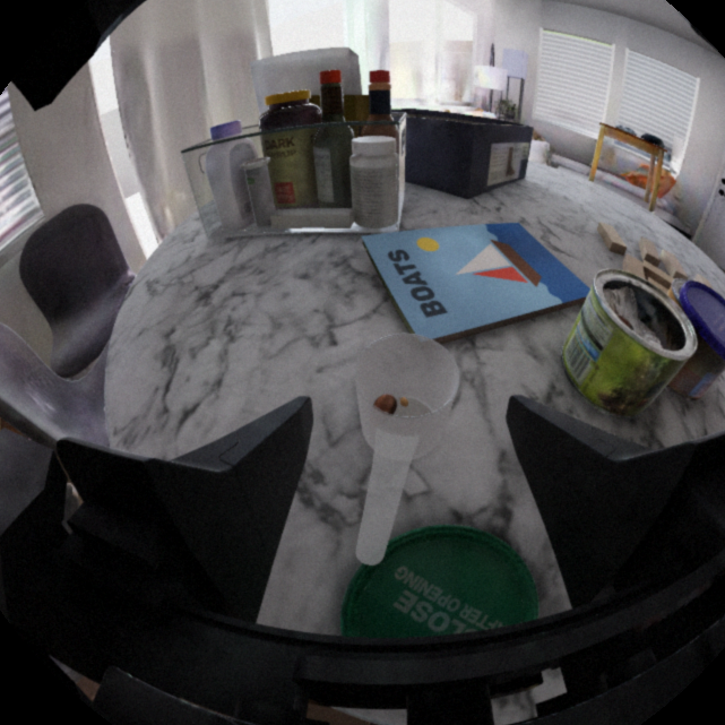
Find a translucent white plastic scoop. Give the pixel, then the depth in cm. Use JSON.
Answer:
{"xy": [398, 371], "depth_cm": 17.1}

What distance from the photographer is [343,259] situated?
0.292 meters

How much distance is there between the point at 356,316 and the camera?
235mm

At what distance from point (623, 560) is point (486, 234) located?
31.0 cm

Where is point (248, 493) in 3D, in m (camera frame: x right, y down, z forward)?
(-0.026, 0.029, 0.063)

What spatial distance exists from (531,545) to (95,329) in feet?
3.559

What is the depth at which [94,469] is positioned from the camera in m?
0.038

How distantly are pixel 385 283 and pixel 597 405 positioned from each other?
0.182m

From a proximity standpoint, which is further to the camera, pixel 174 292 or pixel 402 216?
pixel 402 216

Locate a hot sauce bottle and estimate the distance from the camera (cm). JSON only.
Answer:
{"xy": [377, 103], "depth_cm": 26.6}

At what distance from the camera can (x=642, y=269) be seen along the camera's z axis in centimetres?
25.4

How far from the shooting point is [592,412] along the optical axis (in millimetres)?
164

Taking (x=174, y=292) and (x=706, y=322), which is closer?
(x=706, y=322)

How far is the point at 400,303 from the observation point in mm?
227

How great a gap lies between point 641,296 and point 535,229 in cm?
21.5

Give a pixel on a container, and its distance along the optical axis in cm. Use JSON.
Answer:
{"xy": [285, 195], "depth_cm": 29.8}

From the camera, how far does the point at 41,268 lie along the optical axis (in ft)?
2.195

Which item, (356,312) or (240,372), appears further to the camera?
(356,312)

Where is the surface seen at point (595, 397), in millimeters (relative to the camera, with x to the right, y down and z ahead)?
(149, 24, 162)

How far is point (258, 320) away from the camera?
23.9 centimetres

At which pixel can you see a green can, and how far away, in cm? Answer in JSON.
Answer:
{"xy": [642, 326], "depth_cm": 16.2}

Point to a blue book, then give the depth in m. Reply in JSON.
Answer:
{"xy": [443, 287], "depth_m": 0.238}
